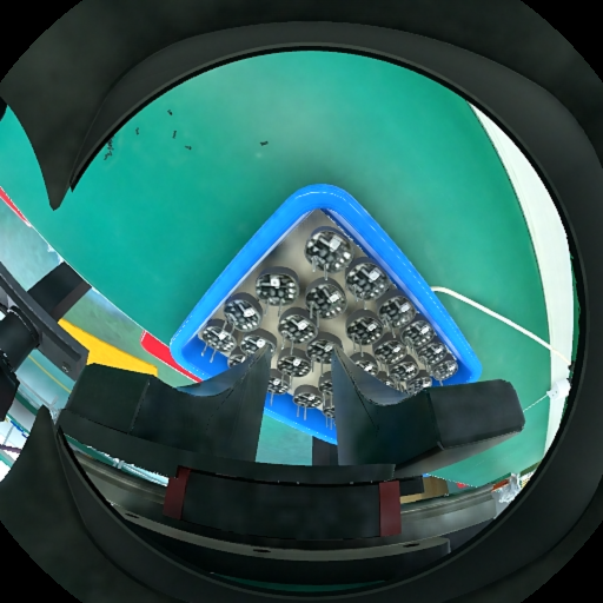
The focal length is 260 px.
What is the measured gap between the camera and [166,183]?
0.436 feet

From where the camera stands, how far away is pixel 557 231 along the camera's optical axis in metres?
0.128

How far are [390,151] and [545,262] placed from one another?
165mm

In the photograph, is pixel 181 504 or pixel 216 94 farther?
pixel 216 94

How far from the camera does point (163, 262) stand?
16.5cm

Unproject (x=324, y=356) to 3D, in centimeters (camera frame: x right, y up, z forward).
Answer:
(1.7, -4.1, 18.9)

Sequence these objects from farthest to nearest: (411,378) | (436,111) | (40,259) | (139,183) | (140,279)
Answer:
1. (40,259)
2. (411,378)
3. (140,279)
4. (139,183)
5. (436,111)

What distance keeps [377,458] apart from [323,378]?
0.159m

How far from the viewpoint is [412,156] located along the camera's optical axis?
0.391 feet

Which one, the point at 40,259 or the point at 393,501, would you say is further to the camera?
the point at 40,259

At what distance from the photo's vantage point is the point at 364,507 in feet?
0.080

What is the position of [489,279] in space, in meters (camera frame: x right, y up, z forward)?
(0.144, 0.017, 0.160)

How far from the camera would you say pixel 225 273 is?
0.449ft

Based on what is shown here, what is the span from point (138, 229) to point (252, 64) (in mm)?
129

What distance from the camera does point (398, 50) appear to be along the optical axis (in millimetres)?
9

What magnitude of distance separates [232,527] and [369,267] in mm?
141

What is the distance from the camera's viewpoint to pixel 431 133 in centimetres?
11.0

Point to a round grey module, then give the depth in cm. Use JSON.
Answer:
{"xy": [311, 393], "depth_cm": 21.8}
